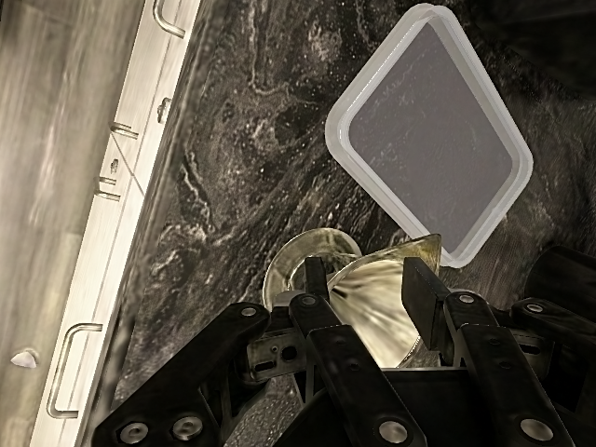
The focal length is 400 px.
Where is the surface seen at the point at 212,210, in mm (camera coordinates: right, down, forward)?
(-61, -9, 289)

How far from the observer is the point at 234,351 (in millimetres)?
105

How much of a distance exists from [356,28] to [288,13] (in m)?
0.06

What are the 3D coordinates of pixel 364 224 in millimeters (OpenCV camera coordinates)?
(59, 1, 354)

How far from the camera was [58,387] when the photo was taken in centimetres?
40.3

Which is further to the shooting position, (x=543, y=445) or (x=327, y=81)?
(x=327, y=81)

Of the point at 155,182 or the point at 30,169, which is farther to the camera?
the point at 30,169

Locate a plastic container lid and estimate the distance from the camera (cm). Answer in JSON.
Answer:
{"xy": [451, 123], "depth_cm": 36.3}

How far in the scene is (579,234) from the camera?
514 millimetres

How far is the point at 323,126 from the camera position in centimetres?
30.9

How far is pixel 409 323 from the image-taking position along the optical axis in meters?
0.31

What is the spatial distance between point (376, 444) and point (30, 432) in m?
1.45

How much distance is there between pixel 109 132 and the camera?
1024 mm

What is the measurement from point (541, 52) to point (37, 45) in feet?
3.32

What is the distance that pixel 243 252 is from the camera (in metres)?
0.31

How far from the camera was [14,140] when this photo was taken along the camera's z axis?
3.087ft

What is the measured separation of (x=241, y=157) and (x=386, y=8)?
0.523 ft

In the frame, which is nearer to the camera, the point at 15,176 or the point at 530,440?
the point at 530,440
